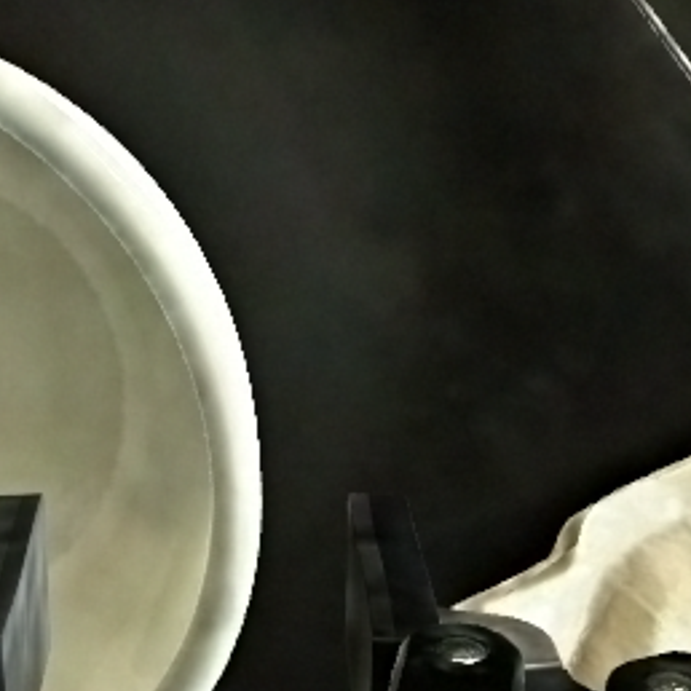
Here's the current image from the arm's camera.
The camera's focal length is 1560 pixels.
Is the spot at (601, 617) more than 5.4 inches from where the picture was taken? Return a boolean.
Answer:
true
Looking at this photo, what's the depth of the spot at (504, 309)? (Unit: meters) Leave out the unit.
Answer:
0.262
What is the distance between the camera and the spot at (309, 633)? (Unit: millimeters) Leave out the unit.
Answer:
286
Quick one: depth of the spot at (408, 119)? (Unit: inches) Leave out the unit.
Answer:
10.0
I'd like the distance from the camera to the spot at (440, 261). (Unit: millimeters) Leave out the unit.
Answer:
261
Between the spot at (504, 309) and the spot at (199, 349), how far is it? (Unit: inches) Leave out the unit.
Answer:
2.9
